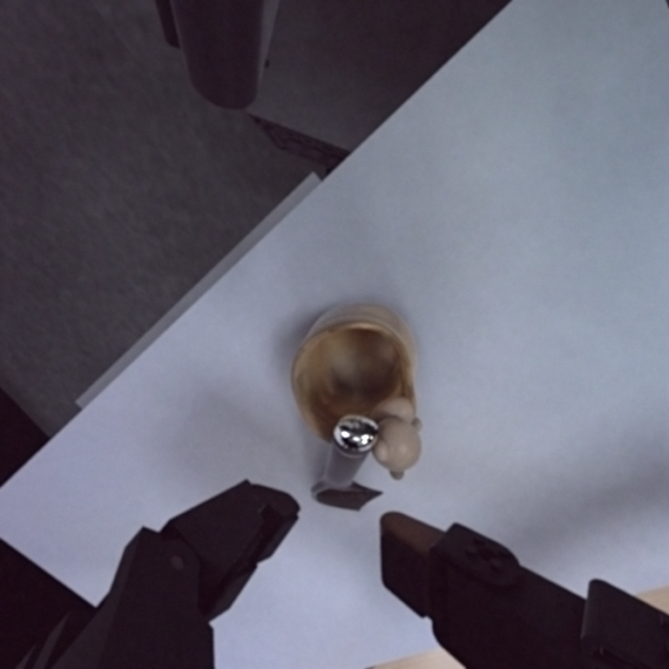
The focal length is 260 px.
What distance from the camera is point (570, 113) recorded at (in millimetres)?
152

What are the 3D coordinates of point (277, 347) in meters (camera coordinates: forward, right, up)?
(0.217, -0.049, -0.011)

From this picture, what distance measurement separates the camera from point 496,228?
17.4 cm

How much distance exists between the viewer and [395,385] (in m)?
0.193

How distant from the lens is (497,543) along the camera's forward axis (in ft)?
0.318

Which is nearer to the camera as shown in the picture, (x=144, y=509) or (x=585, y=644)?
(x=585, y=644)

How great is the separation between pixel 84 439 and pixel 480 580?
36.9cm

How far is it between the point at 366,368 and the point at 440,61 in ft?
1.338

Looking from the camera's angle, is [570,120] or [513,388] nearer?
[570,120]

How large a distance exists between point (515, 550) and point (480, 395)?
186 mm

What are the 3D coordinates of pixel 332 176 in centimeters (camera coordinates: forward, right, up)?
(17.4, -0.1, 10.8)

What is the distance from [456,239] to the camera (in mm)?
178

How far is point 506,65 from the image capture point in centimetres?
14.8

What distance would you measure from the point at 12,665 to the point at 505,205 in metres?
1.531

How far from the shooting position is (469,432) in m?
0.224

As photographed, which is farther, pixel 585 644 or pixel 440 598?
pixel 440 598

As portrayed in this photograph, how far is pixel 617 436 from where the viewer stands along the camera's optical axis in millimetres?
211
